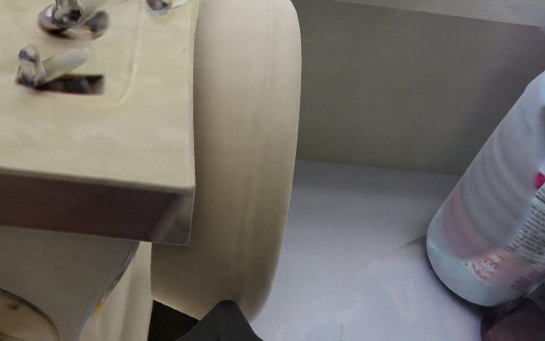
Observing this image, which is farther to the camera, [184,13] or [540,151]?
[540,151]

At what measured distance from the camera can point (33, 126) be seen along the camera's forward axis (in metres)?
0.13

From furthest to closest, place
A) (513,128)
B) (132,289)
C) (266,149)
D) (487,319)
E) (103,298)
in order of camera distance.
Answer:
(487,319)
(513,128)
(132,289)
(103,298)
(266,149)

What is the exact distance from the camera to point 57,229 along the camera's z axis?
0.14 meters

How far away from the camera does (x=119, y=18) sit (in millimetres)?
144

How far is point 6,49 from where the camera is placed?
0.13 m

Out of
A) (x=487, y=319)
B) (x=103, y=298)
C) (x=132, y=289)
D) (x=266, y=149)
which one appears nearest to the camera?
(x=266, y=149)

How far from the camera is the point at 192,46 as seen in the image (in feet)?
0.47

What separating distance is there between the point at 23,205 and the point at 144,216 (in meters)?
0.03

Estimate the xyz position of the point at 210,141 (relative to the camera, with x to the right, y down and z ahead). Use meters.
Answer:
(-0.015, -0.007, 0.149)

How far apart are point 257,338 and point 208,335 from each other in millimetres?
10

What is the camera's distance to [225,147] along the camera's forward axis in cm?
14.8

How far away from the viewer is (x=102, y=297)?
0.18 metres

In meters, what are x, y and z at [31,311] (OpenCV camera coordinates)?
(-0.076, 0.045, 0.187)

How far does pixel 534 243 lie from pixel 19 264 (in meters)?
0.30

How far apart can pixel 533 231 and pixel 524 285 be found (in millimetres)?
66

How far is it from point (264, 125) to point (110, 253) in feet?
0.17

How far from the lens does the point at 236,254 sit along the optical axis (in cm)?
15.2

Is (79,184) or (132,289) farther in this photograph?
(132,289)

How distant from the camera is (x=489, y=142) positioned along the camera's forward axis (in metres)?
0.37

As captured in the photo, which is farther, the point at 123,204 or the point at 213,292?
the point at 213,292

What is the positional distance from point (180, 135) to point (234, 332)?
0.04 metres

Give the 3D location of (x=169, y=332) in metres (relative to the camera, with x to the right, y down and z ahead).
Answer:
(-0.067, 0.104, 0.382)
